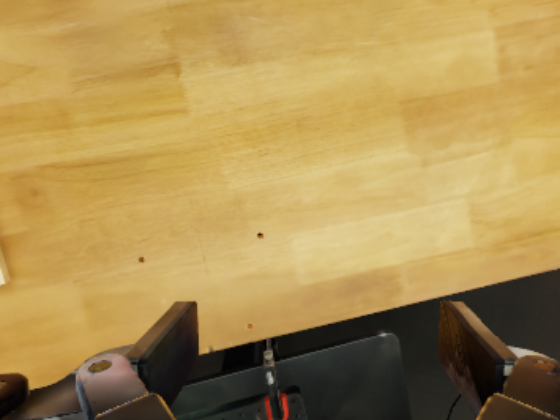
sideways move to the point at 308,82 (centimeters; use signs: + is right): -0.9
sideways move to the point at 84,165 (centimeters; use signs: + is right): -29.1
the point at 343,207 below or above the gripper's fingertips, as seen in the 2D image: above
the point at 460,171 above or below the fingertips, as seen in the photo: above
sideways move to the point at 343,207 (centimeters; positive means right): 3.9
